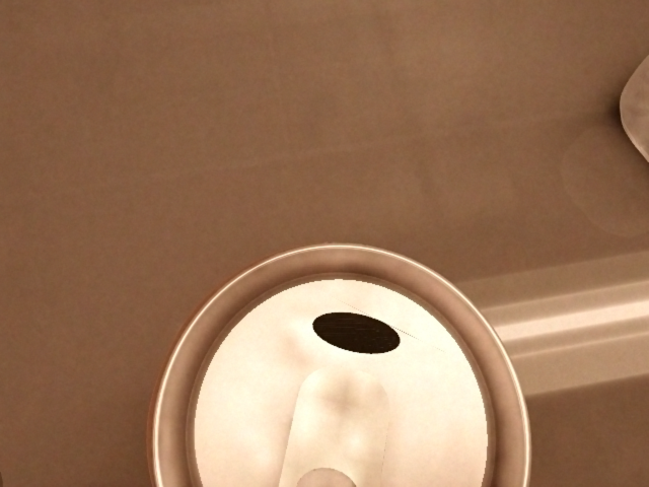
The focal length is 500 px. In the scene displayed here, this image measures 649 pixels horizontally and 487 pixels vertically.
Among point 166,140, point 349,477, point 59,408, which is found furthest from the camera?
point 166,140

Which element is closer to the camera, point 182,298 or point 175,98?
point 182,298

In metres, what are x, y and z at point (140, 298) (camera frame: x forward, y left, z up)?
(0.203, 0.075, -0.023)

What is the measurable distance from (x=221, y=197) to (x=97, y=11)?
12.8 cm

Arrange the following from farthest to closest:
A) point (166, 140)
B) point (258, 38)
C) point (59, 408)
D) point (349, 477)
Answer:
point (258, 38) → point (166, 140) → point (59, 408) → point (349, 477)

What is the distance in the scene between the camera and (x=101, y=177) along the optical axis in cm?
22.3

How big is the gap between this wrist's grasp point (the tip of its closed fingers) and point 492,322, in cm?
11.6

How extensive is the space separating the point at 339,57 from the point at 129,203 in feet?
0.399

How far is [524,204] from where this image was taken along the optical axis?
0.216 meters

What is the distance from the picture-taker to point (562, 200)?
21.7 cm

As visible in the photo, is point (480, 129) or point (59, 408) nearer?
point (59, 408)

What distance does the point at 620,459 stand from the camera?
0.181 m

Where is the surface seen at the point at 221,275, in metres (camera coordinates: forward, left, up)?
(0.206, 0.043, -0.013)

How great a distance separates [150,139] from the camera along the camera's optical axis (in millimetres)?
229

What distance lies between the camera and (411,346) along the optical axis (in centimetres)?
7.9

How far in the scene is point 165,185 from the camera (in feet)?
0.725

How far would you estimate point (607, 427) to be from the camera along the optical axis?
185mm

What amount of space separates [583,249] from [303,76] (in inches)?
5.85

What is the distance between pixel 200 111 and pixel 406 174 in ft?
0.331

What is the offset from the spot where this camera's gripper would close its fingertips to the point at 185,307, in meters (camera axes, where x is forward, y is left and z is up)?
(0.098, 0.056, 0.008)

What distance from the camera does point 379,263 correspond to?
0.082 m

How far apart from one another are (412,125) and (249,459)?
0.187 m

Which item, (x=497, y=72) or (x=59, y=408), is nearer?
(x=59, y=408)

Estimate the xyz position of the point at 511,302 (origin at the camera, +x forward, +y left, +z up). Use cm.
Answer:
(20.1, -7.6, -2.4)

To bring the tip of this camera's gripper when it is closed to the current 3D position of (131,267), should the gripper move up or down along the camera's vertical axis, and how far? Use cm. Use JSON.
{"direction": "up", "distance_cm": 2.4}

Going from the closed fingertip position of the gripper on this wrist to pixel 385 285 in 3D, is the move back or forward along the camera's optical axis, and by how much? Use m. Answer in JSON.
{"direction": "back", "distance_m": 0.021}

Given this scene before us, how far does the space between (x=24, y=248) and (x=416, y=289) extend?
0.191 m
